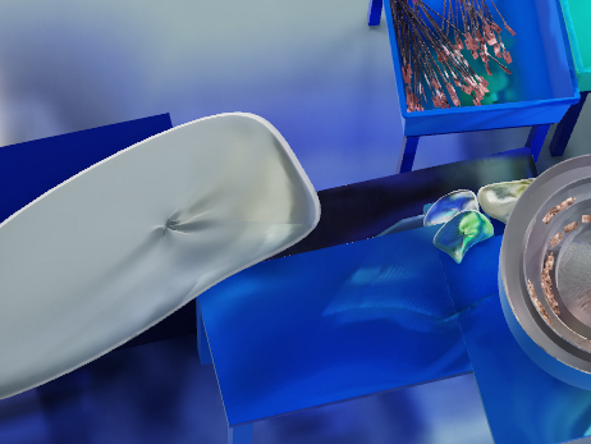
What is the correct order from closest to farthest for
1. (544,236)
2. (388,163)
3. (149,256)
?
(544,236), (149,256), (388,163)

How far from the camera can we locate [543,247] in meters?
3.69

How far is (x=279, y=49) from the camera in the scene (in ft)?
15.87

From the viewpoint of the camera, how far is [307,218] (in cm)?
401.5

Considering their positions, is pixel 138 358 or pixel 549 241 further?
pixel 138 358

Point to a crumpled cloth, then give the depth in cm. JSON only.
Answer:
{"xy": [459, 238], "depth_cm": 401.8}

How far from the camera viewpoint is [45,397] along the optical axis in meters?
4.43

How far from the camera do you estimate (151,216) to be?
3.98 m

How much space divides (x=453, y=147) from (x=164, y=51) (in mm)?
805

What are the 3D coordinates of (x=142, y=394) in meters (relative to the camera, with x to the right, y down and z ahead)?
(-0.373, 0.422, 4.446)

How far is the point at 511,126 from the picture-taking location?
434.8cm

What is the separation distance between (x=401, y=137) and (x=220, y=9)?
1.982 ft

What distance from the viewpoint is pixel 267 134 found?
410.3cm

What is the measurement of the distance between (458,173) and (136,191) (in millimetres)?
836

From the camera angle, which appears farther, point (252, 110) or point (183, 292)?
point (252, 110)

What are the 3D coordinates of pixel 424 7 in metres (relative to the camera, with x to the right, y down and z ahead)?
(0.313, -0.524, 4.437)

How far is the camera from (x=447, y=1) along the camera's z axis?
14.693 feet

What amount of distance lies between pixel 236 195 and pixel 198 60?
90.9 centimetres
